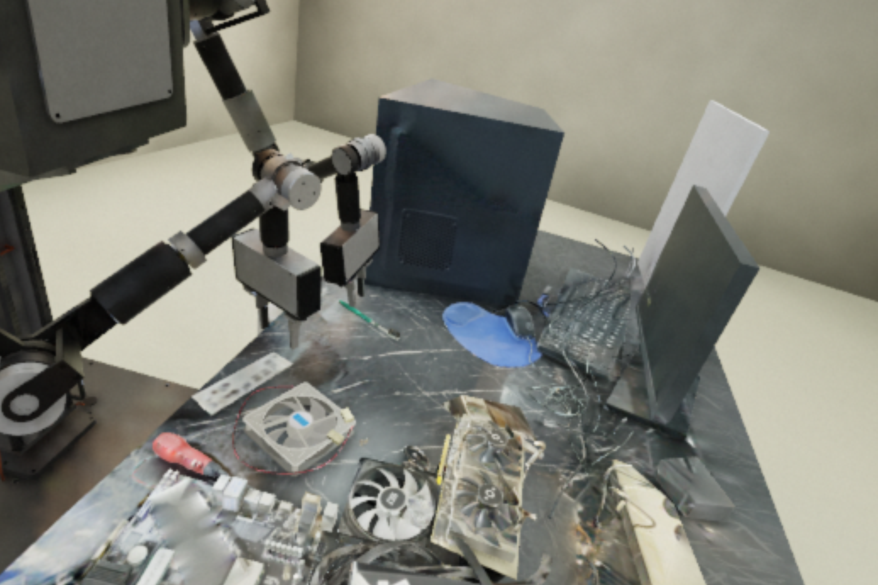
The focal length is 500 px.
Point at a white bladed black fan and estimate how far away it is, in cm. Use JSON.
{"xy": [394, 507], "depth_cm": 66.0}
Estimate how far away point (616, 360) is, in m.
1.06
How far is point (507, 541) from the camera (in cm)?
57.7
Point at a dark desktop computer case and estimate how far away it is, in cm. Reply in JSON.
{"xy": [431, 177], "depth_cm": 104.0}
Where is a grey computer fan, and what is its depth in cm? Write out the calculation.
Location: (299, 424)
Edge pixels: (265, 450), (330, 402)
Span in pixels = √((330 - 265)² + (450 - 402)²) = 81 px
Actual span ≈ 12.1 cm
Distance = focal length × actual span / span in pixels = 500 × 12.1 / 81 = 74.7 cm
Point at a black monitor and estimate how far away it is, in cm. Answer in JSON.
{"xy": [716, 263], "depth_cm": 76.1}
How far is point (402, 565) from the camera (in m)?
0.60
